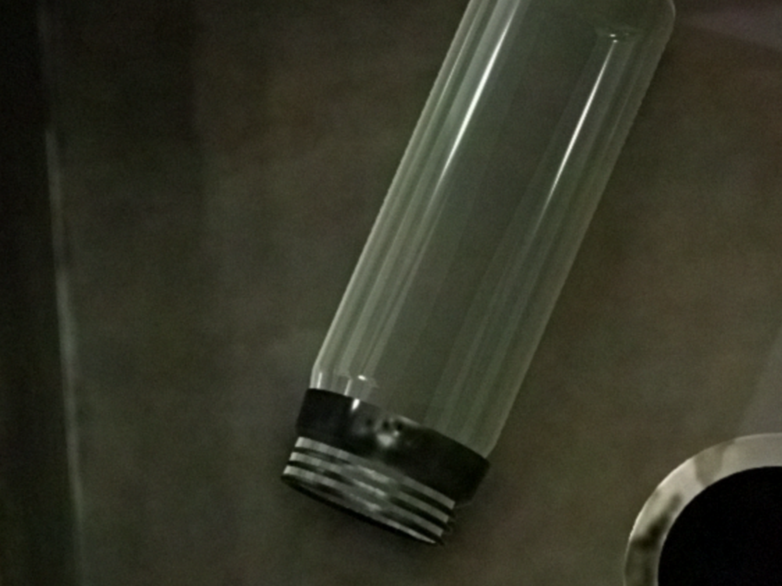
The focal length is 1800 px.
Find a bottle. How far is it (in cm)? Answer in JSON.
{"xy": [500, 173], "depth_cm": 59.2}
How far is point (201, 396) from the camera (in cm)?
66.7
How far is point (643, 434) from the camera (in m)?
0.648
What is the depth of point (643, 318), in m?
0.650
